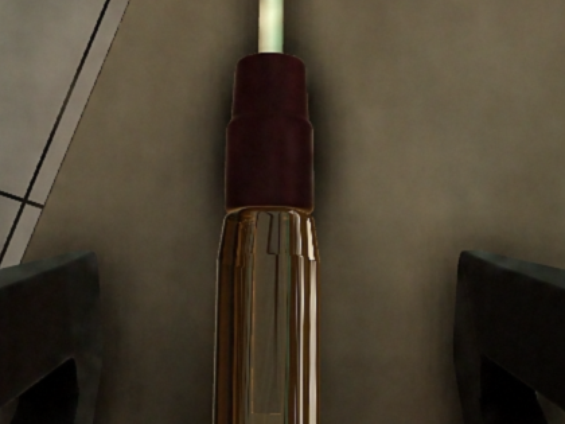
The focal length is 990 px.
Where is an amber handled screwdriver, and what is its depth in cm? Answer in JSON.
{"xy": [275, 259], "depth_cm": 11.7}
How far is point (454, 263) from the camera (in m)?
0.128
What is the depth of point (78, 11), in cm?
94.0
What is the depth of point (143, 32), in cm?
13.7
